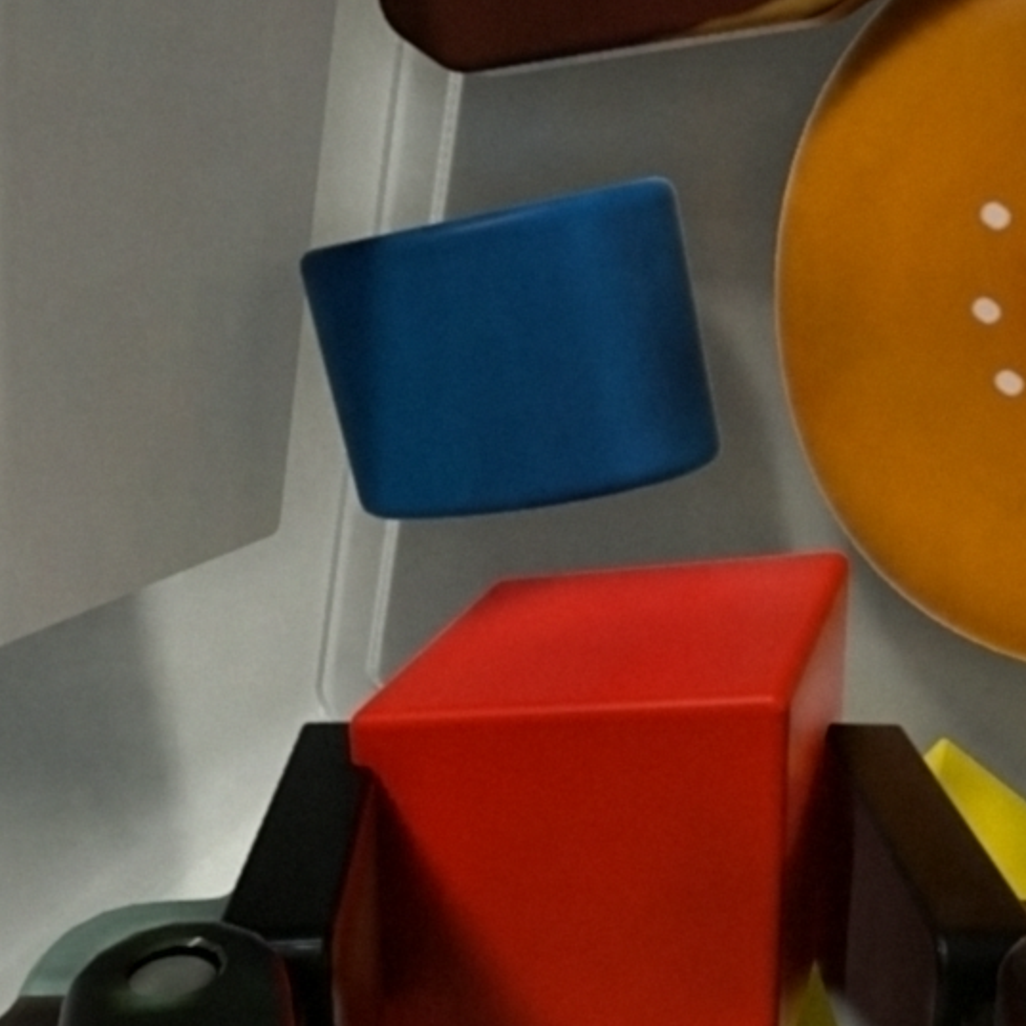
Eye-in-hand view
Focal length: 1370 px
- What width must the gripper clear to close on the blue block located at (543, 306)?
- 39 mm
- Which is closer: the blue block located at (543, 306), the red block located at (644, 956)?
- the red block
